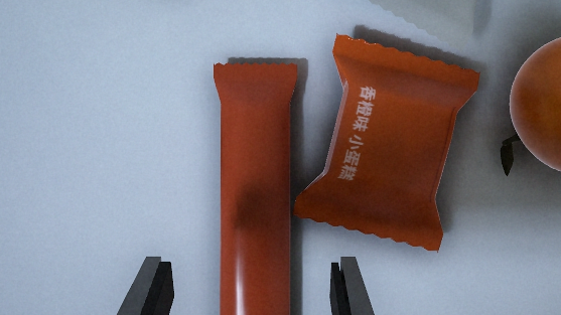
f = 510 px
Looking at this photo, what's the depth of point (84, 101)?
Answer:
18.8 centimetres.
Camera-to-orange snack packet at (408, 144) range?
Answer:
16.7 centimetres.
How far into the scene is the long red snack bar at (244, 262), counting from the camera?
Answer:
17.4 centimetres.
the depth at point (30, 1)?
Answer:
18.9 centimetres.
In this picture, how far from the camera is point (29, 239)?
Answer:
18.7 centimetres.
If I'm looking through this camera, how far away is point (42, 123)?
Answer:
18.8 centimetres.
